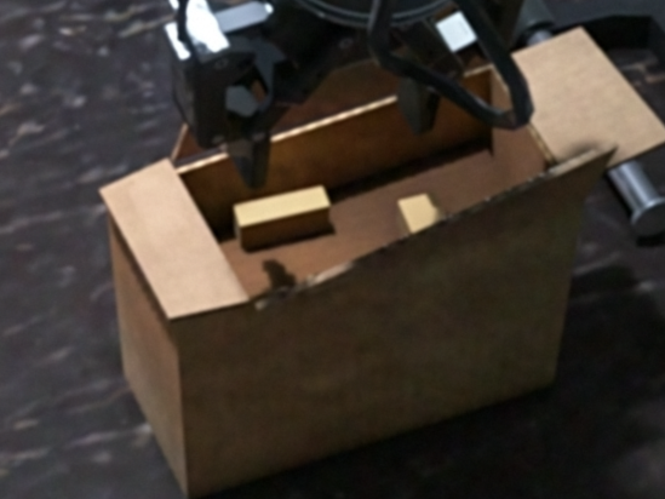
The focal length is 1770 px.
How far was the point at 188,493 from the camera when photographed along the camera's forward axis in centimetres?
77.6

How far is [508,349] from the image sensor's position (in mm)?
796

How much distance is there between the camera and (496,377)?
80.7 cm

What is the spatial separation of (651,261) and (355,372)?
0.660ft

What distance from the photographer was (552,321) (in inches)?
31.27

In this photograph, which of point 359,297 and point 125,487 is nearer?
point 359,297

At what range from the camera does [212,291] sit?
701 millimetres

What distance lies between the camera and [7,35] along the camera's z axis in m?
1.001

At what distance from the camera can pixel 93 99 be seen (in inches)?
37.96

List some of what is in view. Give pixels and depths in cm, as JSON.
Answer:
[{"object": "wooden block", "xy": [270, 224], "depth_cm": 77.2}]

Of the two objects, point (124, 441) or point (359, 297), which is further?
point (124, 441)

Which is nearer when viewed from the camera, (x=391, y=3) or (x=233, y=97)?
(x=391, y=3)

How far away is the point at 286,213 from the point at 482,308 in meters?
0.095

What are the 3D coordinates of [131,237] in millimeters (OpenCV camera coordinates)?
(-82, -5, 721)

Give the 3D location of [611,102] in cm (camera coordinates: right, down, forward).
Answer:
(12.2, -6.5, 77.4)

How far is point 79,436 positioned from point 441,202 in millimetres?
196

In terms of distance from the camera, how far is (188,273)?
0.708 meters

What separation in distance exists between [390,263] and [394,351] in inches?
2.48
